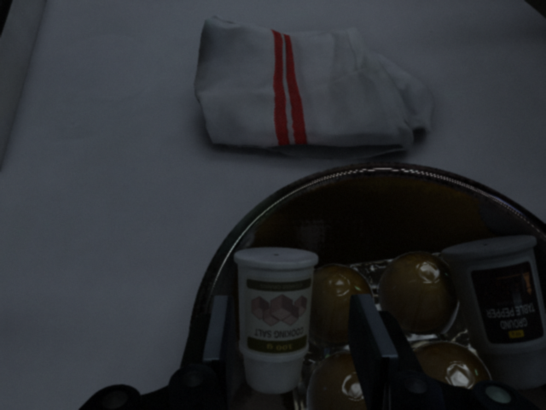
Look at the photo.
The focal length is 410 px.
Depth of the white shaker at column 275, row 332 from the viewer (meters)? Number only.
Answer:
0.201
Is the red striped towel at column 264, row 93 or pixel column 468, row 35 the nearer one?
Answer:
red striped towel at column 264, row 93
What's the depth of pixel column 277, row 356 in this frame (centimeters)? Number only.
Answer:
20.3
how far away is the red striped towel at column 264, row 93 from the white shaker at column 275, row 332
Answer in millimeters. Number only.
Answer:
220
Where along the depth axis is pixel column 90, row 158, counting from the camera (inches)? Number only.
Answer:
15.1
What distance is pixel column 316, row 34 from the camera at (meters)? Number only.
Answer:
0.407
